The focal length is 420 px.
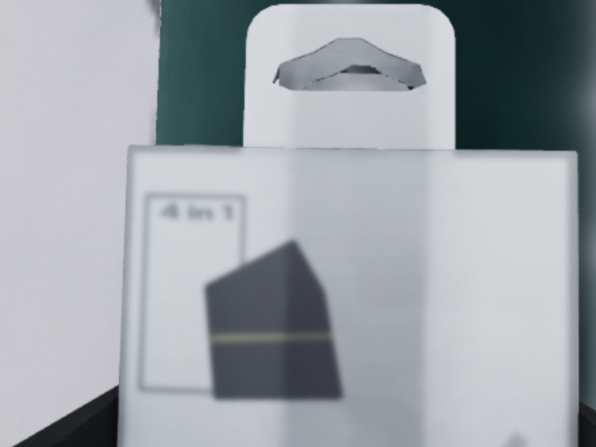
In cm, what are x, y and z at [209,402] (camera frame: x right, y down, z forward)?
(-1.8, 3.6, 9.4)

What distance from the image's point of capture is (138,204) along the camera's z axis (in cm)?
9.3

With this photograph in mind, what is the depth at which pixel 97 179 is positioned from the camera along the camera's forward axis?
0.516ft

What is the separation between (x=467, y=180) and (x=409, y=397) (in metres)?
0.046

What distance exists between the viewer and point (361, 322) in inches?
3.51

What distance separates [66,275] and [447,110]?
0.143 m

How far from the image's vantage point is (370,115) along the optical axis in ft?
0.278

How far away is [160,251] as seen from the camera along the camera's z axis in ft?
0.306

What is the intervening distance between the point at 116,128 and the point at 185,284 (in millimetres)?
88

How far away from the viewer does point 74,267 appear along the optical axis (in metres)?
0.160

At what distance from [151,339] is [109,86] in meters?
0.102

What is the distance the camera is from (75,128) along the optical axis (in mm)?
157

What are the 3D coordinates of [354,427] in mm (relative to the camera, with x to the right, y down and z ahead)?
(12, 41, 91)

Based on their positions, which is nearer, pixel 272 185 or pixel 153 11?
pixel 272 185

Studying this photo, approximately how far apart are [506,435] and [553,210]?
0.046 meters

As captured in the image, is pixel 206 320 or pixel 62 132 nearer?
pixel 206 320

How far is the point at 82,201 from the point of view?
0.159 meters

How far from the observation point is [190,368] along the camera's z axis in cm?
9.4

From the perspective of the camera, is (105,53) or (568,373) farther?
(105,53)

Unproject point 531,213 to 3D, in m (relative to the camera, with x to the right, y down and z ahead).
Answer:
(0.048, -0.002, 0.083)
